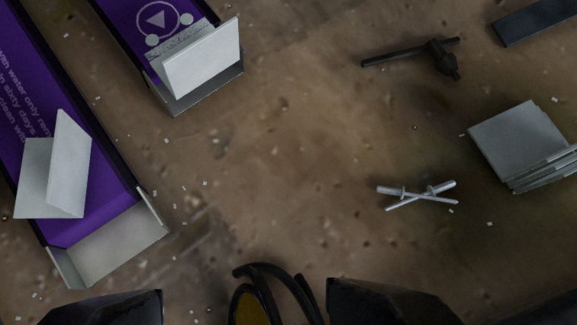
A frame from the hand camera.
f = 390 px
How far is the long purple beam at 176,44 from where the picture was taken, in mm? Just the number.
218
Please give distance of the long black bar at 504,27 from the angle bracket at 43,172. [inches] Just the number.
10.9
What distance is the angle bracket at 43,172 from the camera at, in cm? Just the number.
19.7
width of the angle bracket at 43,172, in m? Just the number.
0.035
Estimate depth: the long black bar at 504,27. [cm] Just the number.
23.7
